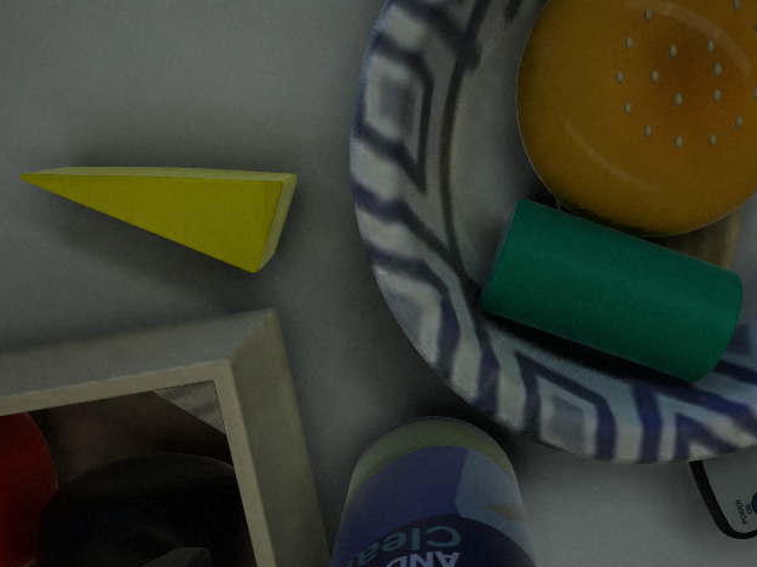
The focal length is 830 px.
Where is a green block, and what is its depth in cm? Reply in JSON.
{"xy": [613, 317], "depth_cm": 20.2}
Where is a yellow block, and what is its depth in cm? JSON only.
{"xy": [236, 217], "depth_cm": 20.3}
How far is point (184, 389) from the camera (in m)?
0.179
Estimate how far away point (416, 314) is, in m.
0.200
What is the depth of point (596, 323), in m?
0.204
